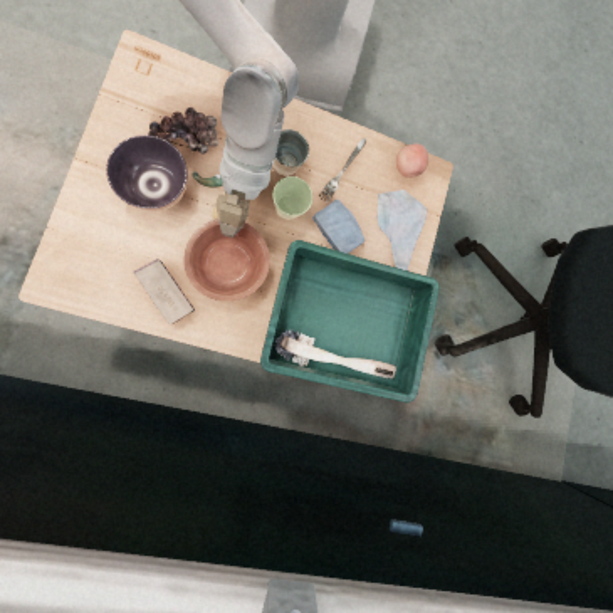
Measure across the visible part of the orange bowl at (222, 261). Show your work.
Actual size ≈ 16.7 cm
Edges: (183, 260), (269, 260)
Size in the image = 269 − 183 = 86 px
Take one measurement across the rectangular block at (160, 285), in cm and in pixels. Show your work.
Actual size ≈ 12.7 cm
Edges: (146, 264), (183, 318)
Size in the image = √((183 − 146)² + (318 − 264)²) = 65 px
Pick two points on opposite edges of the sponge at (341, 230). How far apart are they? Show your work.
Actual size ≈ 11.3 cm
Edges: (325, 206), (354, 249)
Size in the image = √((354 − 325)² + (249 − 206)²) = 52 px
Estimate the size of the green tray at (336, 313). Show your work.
Actual size ≈ 33.5 cm
Edges: (274, 303), (428, 341)
Size in the image = √((428 − 274)² + (341 − 303)²) = 159 px
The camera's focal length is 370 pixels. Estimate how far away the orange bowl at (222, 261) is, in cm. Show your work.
Distance from the camera = focal length × actual size ÷ size in the image = 370 × 16.7 ÷ 86 = 71.8 cm
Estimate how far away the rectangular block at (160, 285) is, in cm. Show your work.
Distance from the camera = focal length × actual size ÷ size in the image = 370 × 12.7 ÷ 65 = 72.3 cm
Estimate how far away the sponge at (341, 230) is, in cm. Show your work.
Distance from the camera = focal length × actual size ÷ size in the image = 370 × 11.3 ÷ 52 = 80.4 cm
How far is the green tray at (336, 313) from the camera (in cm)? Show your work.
Distance from the camera = focal length × actual size ÷ size in the image = 370 × 33.5 ÷ 159 = 78.0 cm
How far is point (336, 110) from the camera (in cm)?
117.2
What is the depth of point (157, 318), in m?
0.744
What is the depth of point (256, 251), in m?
0.763
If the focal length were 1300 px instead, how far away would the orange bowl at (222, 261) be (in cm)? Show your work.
Distance from the camera = focal length × actual size ÷ size in the image = 1300 × 16.7 ÷ 86 = 252.4 cm
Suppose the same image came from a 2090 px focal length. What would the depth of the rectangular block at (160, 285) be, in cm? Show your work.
Distance from the camera = focal length × actual size ÷ size in the image = 2090 × 12.7 ÷ 65 = 408.4 cm
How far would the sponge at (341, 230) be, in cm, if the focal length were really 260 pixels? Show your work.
Distance from the camera = focal length × actual size ÷ size in the image = 260 × 11.3 ÷ 52 = 56.5 cm
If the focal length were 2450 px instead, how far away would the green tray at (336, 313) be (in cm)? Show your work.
Distance from the camera = focal length × actual size ÷ size in the image = 2450 × 33.5 ÷ 159 = 516.2 cm
